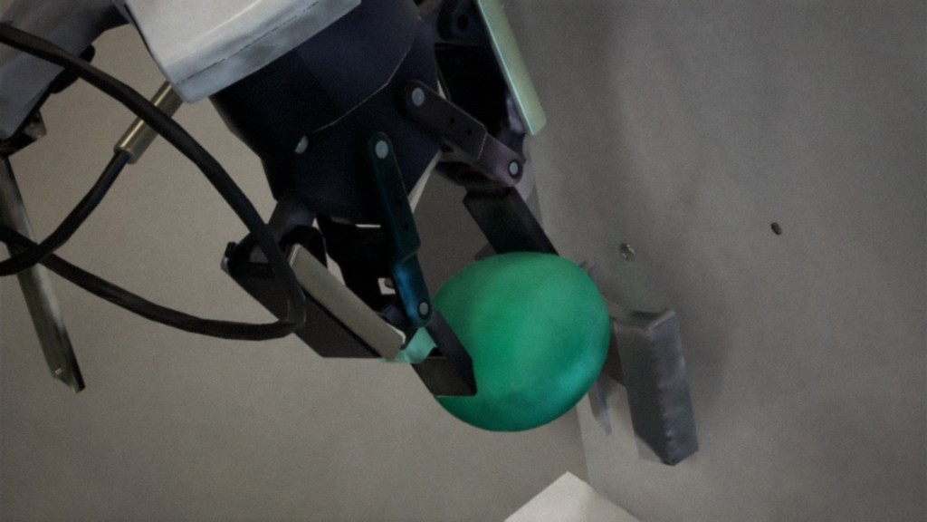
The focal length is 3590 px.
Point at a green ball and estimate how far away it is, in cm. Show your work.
Location: (552, 356)
Opposite edges: (518, 432), (523, 251)
Apparent size = √((523 - 518)² + (432 - 251)²) = 181 px
True size ≈ 6.3 cm
Depth = focal length · true size / apparent size = 3590 · 6.3 / 181 = 125.0 cm
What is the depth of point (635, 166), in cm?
129.7
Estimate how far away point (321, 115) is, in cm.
114.3
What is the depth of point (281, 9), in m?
1.06
